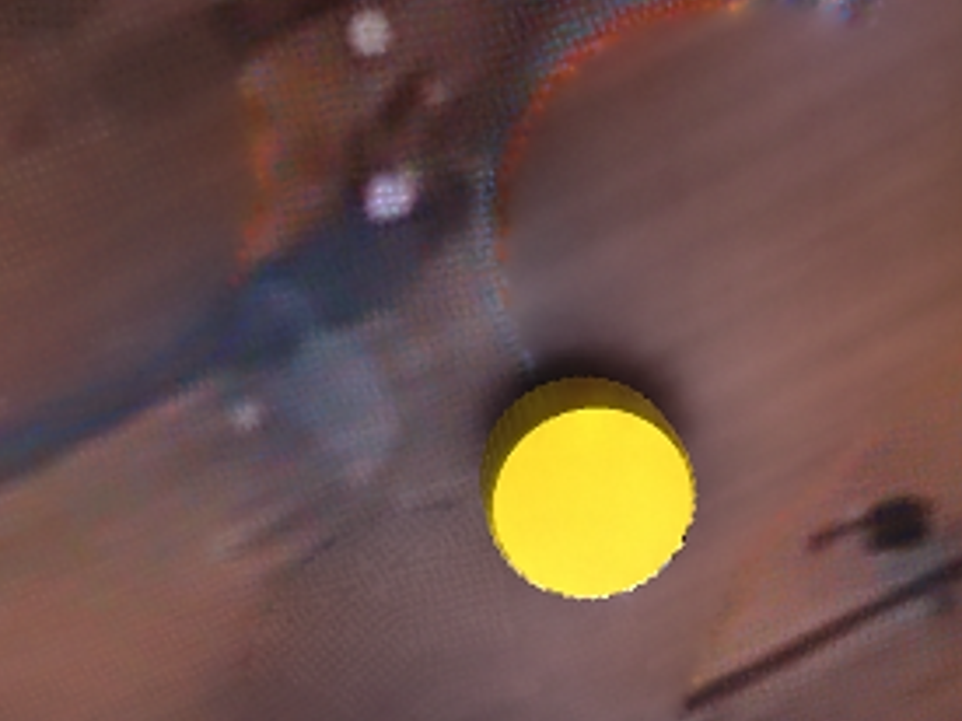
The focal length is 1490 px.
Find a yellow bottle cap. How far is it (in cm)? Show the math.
Pixel: (571, 481)
Opposite edges: (587, 378), (587, 598)
Apparent size = 598 - 378 = 220 px
Real size ≈ 3.2 cm
Distance from the camera = focal length × real size / apparent size = 1490 × 3.2 / 220 = 21.7 cm
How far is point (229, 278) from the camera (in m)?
0.217
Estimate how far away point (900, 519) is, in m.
0.234
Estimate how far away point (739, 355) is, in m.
0.224
